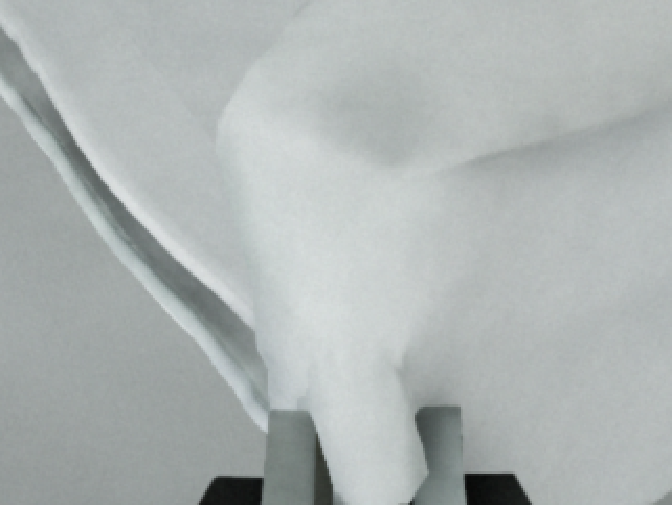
Looking at the surface at 216,231 and the surface at 641,265, the one further back is the surface at 216,231.
Between the surface at 164,480 and the surface at 375,493, the one lying at greater depth is the surface at 164,480.
From the lens, the surface at 306,384 is about 131mm away.
